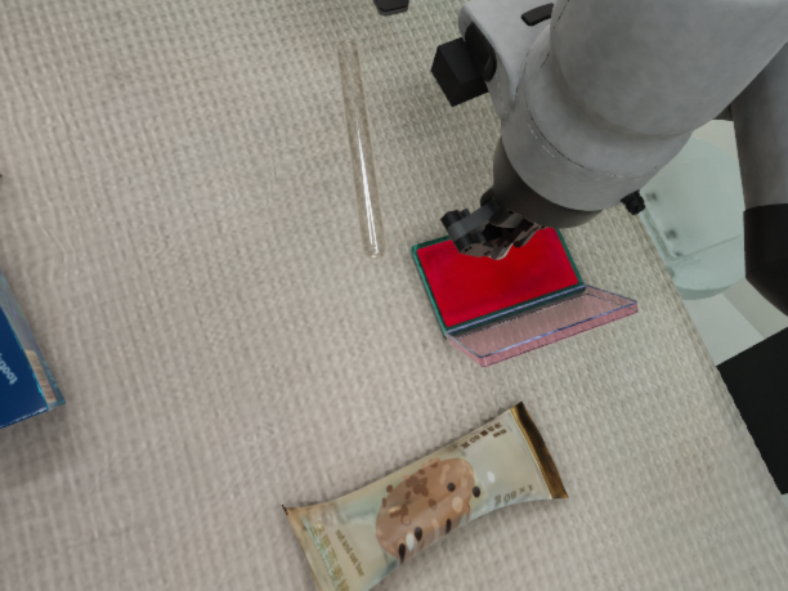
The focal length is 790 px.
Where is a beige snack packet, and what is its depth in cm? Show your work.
Location: (522, 470)
Endpoints: (305, 556), (548, 450)
Size in pixels = √((548 − 305)² + (556 − 450)²) = 265 px
Actual size ≈ 18.3 cm
Distance = focal length × actual size ÷ size in pixels = 790 × 18.3 ÷ 265 = 54.6 cm
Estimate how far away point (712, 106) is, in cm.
31.6
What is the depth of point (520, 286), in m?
0.627
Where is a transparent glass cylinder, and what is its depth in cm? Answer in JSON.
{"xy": [349, 83], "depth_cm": 64.7}
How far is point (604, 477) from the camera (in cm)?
59.5
